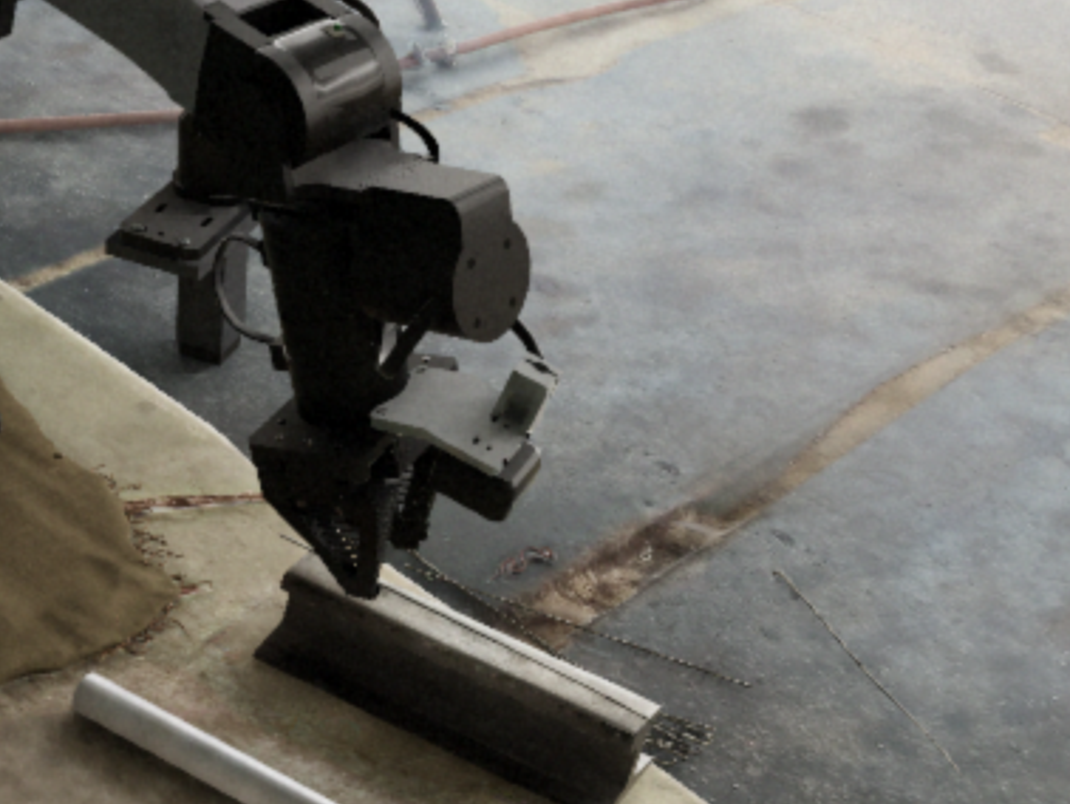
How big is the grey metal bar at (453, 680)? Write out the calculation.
True size ≈ 24.0 cm
Opposite edges: (287, 600), (643, 772)
Size in pixels = √((643 - 287)² + (772 - 600)²) = 395 px
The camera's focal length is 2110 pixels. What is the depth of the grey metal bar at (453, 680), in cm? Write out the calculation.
Depth = focal length · true size / size in pixels = 2110 · 24.0 / 395 = 128.2 cm
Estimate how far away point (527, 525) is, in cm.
160.8
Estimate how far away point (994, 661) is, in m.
1.528
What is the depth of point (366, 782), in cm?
118.5
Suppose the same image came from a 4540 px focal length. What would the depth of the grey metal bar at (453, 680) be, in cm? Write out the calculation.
Depth = focal length · true size / size in pixels = 4540 · 24.0 / 395 = 275.8 cm
